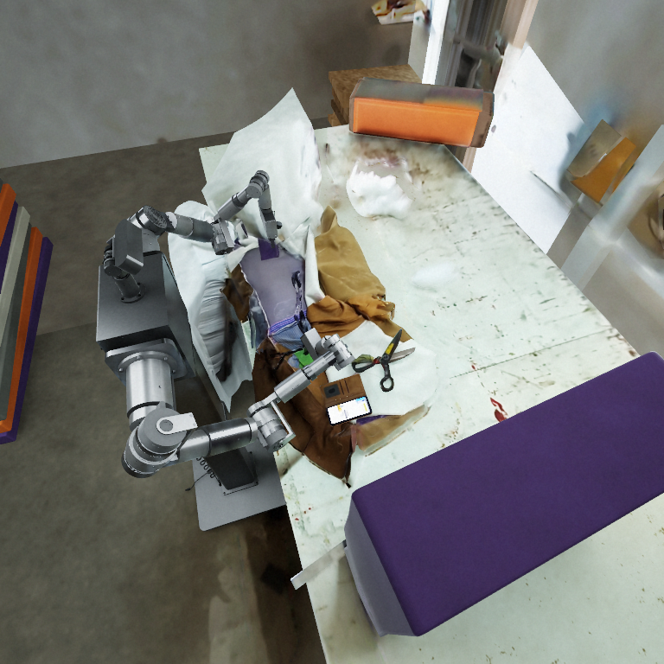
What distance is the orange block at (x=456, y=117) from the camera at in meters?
roughly 2.55 meters

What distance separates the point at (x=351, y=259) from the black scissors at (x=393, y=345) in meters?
roughly 0.44 meters

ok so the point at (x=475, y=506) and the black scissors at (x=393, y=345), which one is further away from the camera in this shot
the black scissors at (x=393, y=345)

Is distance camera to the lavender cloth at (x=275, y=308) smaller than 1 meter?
no

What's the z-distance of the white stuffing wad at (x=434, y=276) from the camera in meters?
roughly 1.95 meters

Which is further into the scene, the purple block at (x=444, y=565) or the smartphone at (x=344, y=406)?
the smartphone

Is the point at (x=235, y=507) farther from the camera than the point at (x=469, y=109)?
no

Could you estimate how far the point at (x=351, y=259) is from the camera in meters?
roughly 1.79 meters

